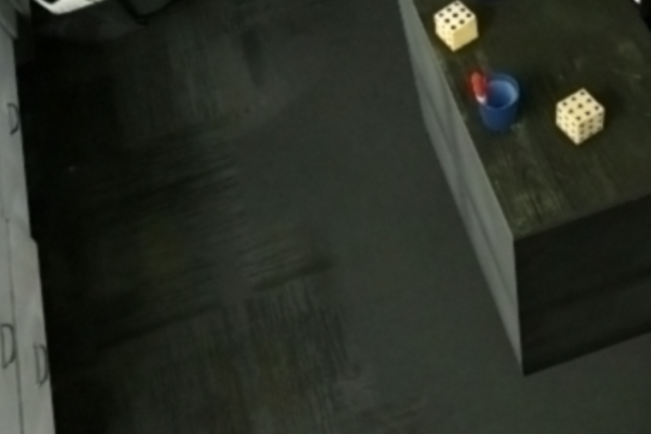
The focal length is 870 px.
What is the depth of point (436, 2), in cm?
171.7
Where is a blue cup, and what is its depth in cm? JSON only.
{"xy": [507, 92], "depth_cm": 153.0}
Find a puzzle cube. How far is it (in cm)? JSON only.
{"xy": [588, 111], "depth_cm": 146.6}
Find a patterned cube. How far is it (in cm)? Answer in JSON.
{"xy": [453, 21], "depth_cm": 161.0}
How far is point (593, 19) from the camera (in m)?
1.64
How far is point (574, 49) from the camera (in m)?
1.61
